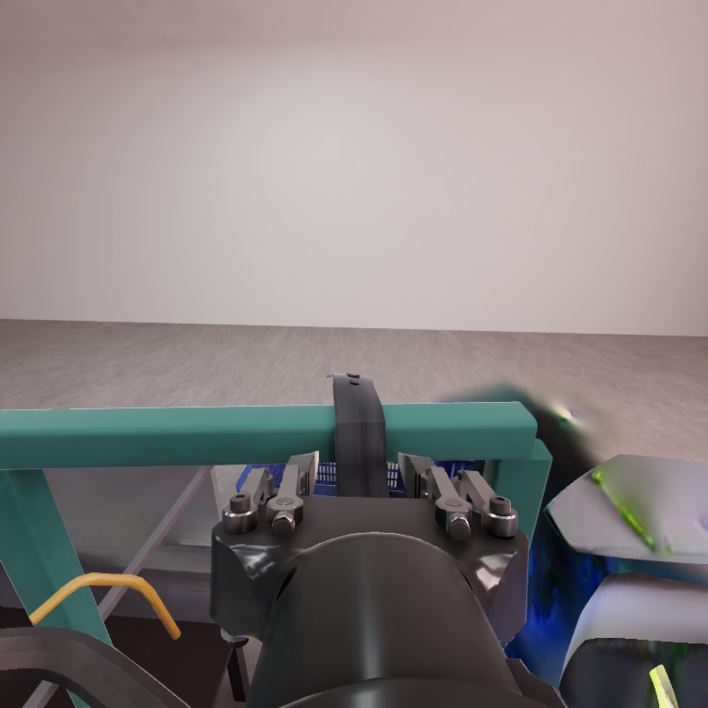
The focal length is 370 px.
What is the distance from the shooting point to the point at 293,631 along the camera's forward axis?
62 millimetres

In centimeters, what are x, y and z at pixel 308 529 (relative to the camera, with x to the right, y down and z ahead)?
(-1.3, 5.2, 10.9)

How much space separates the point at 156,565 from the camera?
0.799 meters

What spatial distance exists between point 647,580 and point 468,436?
111.0cm

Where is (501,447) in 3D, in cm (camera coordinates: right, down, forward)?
(9.5, 6.0, 24.0)

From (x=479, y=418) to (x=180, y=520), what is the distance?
28.39 inches

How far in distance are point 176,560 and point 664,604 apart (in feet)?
3.249

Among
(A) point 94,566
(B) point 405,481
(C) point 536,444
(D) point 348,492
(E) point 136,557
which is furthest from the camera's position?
(A) point 94,566

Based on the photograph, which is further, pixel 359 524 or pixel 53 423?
pixel 53 423

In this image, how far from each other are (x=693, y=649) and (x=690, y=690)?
0.205ft

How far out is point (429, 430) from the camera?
0.233m

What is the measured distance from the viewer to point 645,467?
105.6cm

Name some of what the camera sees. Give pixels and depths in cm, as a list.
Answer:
- long black strip (350, 472): 22.2 cm

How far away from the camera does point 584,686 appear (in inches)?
19.53

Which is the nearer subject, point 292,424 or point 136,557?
point 292,424

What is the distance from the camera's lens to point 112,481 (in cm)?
71.4

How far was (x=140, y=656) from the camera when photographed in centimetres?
79.9

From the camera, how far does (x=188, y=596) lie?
83.1cm
